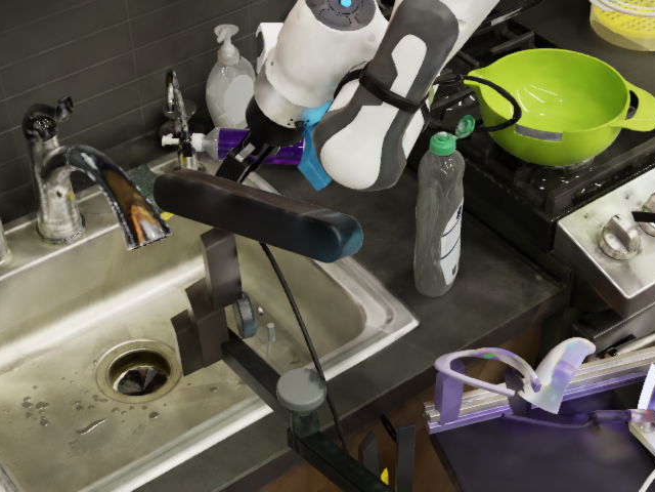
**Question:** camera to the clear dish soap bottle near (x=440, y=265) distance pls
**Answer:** 4.9 ft

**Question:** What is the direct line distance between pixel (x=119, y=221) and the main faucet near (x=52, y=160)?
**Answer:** 0.6 ft

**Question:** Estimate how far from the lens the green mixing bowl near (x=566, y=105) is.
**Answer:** 5.3 ft

